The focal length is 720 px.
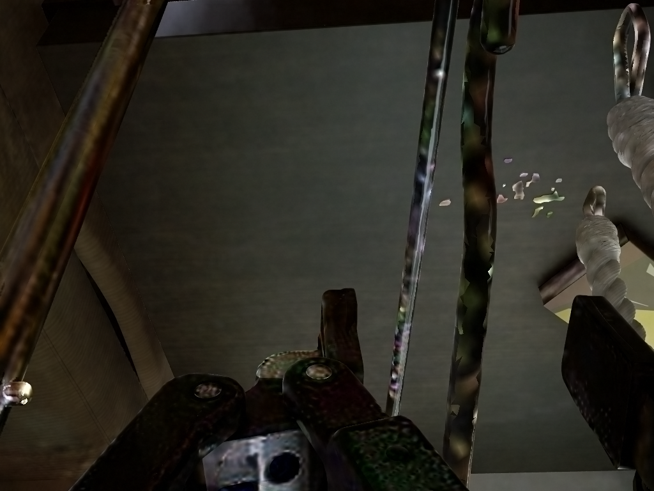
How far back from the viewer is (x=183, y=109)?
0.48 meters

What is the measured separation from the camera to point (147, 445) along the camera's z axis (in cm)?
10.0

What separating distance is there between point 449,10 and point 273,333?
0.46 m

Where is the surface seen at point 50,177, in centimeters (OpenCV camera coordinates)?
(-11.8, -2.9, 30.6)

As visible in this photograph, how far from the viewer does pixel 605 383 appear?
0.467ft

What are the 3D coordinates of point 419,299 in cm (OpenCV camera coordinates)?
(7.9, 4.6, 60.8)

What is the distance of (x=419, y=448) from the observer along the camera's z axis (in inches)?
3.62

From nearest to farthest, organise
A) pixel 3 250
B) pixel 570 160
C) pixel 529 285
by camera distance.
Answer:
pixel 3 250, pixel 570 160, pixel 529 285

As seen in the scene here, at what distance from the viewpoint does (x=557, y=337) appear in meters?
0.64

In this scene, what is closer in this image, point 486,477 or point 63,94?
point 63,94

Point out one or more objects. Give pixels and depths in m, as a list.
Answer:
- clothes rack (78, 146): 0.323 m
- white rope (638, 156): 0.223 m
- black hanger (492, 23): 0.145 m

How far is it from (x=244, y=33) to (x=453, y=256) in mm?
243

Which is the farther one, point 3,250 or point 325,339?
point 3,250

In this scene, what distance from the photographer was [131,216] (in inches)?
21.62

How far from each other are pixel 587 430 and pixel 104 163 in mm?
600

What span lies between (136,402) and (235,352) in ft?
0.89

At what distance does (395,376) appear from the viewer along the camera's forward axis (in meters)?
0.34

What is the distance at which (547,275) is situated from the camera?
58.5 centimetres
